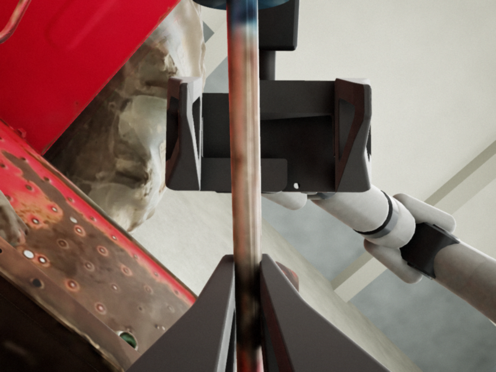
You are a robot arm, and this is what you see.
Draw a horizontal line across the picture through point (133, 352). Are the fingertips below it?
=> No.
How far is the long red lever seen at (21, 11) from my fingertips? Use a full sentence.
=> The Euclidean distance from the gripper fingertips to the long red lever seen at (21, 11) is 44.3 centimetres.
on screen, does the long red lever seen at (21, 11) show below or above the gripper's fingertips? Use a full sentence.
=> The long red lever seen at (21, 11) appears above the gripper's fingertips in the image.
